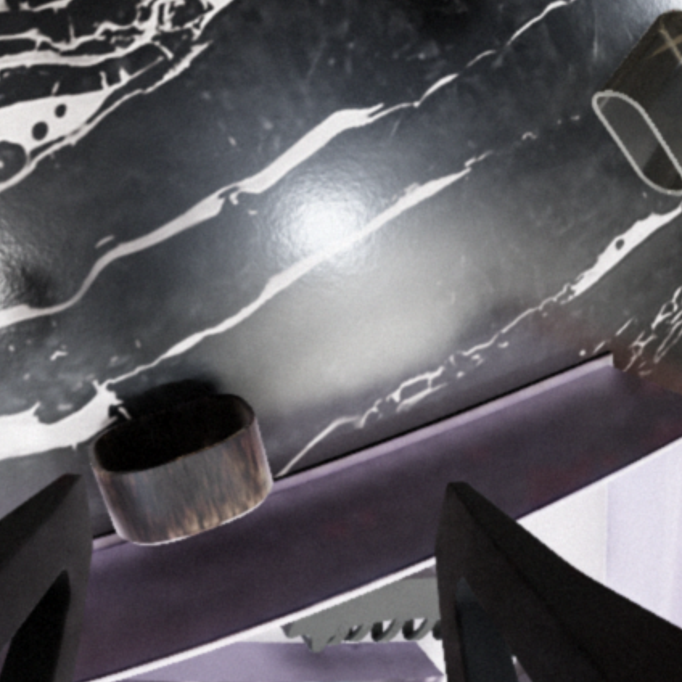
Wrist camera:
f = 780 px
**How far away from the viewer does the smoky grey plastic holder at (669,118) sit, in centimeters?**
Somewhere near 22.9 cm.

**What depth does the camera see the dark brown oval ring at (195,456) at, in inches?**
That's 7.1 in.

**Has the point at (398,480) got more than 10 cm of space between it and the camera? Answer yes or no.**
Yes.

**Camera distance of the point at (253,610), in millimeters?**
That's 176 mm.

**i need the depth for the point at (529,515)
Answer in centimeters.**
The camera is 19.4 cm from the point at (529,515).

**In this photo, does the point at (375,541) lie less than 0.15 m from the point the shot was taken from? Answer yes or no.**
No.

